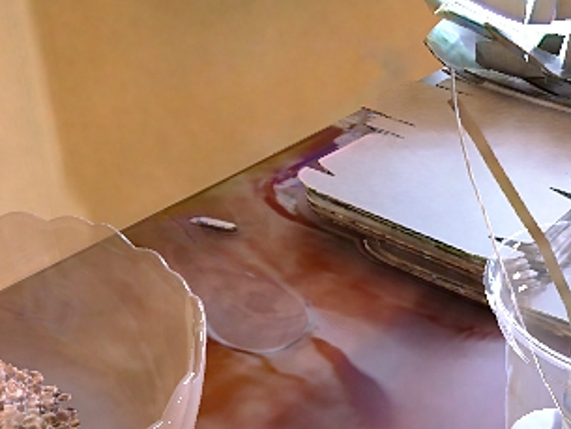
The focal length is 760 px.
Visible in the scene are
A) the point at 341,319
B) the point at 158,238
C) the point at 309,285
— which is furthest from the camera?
the point at 158,238

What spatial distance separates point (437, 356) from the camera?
1.289 feet

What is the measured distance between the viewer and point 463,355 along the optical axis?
0.39 meters

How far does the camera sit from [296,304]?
0.43m

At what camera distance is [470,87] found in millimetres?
643

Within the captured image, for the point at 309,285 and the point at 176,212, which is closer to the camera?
the point at 309,285

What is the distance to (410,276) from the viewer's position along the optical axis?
0.46m

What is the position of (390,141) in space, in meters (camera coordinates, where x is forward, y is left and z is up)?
(0.552, -0.076, 0.052)

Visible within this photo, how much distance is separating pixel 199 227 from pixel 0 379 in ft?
0.58

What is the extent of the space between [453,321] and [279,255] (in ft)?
0.39

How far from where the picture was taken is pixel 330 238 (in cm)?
49.2

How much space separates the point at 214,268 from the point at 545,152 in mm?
251

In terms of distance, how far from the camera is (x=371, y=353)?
0.40 meters

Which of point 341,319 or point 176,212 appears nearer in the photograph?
point 341,319

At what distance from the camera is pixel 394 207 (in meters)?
0.47

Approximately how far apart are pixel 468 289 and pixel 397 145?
150 mm

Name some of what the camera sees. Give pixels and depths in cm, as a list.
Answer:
- unfolded box (478,2): 71.7 cm
- flattened packaging (497,77): 65.7 cm

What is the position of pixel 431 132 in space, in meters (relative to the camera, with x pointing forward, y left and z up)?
(0.566, -0.109, 0.060)
